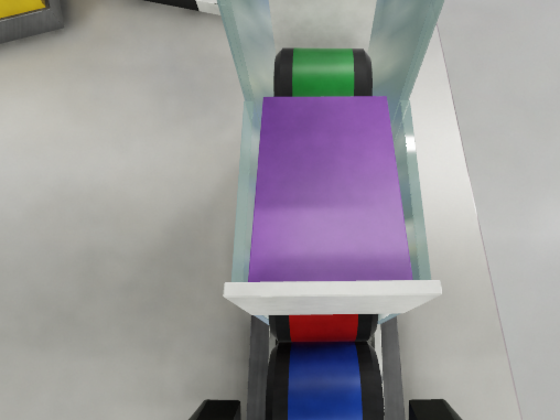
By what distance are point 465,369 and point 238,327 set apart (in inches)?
4.08

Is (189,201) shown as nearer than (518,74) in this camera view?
Yes

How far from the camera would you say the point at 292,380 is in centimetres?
10.7

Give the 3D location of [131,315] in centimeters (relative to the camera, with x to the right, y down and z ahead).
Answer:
(-6.8, 4.9, 17.1)

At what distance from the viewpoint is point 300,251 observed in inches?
3.43

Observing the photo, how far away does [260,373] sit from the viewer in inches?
5.78

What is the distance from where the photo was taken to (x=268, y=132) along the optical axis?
10.8cm

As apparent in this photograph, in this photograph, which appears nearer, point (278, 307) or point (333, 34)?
point (278, 307)

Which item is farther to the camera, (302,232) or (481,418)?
(481,418)

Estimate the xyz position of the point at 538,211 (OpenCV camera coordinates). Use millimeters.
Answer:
(764, 2, 975)

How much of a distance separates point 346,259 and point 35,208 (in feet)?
0.591

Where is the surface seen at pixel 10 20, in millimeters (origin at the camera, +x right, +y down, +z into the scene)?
(-154, -109, 233)

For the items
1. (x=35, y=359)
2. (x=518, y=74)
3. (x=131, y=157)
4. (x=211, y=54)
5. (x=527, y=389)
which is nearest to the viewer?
(x=35, y=359)

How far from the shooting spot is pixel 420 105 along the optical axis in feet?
0.662

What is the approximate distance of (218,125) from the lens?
20.9 cm

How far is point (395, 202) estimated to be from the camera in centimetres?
9.2

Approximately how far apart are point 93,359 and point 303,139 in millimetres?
139

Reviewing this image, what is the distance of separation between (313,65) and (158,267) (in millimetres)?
117

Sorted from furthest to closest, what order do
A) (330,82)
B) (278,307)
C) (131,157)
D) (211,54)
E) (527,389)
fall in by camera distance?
(527,389)
(211,54)
(131,157)
(330,82)
(278,307)

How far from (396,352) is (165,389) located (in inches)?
3.97

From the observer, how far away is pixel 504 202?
996mm

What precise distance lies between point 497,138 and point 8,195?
4.038 feet

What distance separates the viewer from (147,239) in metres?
0.186
